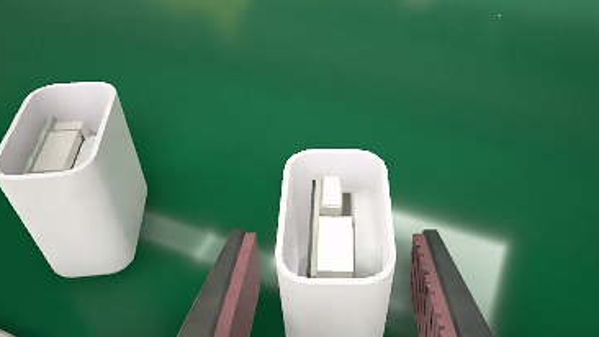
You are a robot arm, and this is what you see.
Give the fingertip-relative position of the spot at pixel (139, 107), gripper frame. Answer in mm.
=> 88 to the left, 18 up and 97 forward
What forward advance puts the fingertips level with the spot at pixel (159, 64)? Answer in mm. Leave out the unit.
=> 130
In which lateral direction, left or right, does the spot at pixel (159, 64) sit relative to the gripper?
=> left
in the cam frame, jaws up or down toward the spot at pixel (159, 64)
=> up
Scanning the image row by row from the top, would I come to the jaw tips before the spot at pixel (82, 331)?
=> yes
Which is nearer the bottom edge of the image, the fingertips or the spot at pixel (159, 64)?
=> the fingertips
